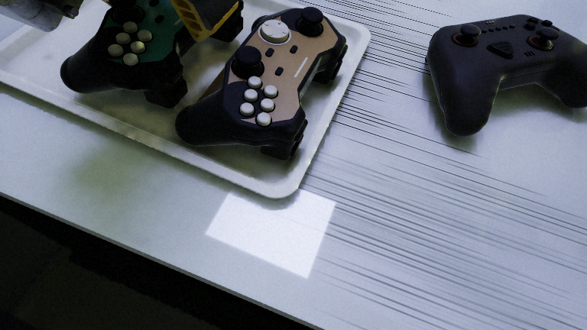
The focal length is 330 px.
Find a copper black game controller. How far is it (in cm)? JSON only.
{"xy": [259, 114], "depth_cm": 21.0}
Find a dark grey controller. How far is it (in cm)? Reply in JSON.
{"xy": [515, 54], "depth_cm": 26.4}
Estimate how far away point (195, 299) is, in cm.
63.4
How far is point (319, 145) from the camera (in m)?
0.262
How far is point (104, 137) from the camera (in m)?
0.252
